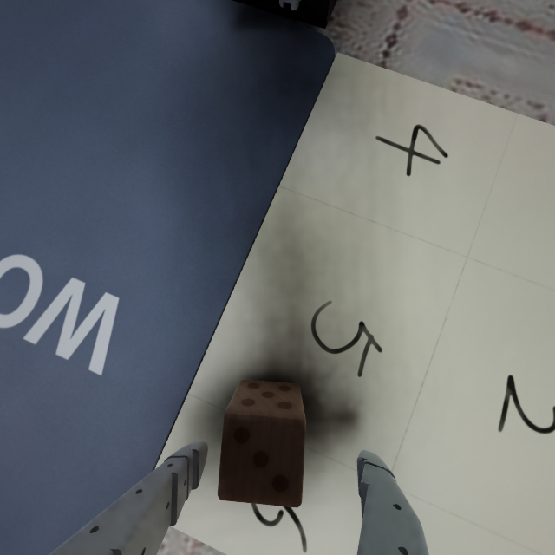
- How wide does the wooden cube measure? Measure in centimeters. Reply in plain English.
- The width of the wooden cube is 2.9 centimetres.
